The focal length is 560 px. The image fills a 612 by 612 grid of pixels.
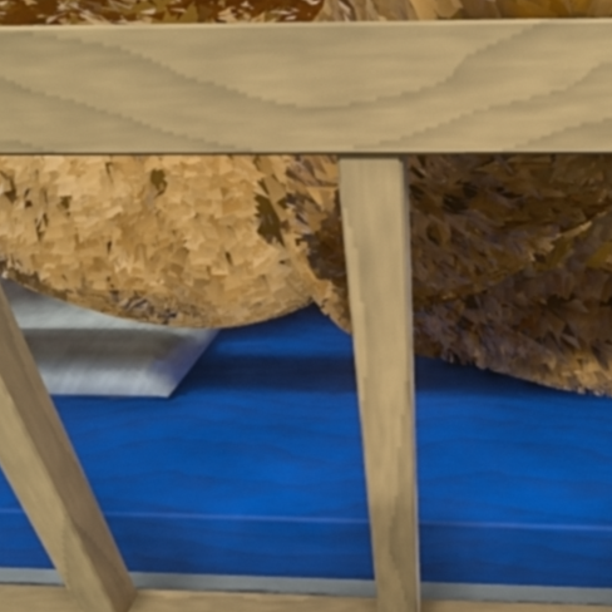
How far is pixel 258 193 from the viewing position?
4.56 inches

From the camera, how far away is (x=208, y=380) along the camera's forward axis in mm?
146

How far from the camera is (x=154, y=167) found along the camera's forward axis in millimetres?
112

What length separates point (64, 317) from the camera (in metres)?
0.155

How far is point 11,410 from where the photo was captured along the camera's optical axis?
7.6 cm

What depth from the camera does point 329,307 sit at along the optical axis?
130 mm

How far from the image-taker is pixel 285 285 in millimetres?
133

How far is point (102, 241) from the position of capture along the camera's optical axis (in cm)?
12.2

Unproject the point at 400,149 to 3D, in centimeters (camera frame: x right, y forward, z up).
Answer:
(0.9, 5.0, 1.3)

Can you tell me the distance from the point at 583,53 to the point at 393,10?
0.024m

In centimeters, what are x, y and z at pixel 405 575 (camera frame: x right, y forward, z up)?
(1.5, 7.4, -3.9)

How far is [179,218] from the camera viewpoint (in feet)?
0.384

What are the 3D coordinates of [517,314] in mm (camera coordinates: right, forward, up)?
(39, 97, -2)

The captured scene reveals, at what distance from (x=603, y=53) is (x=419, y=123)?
1.6cm
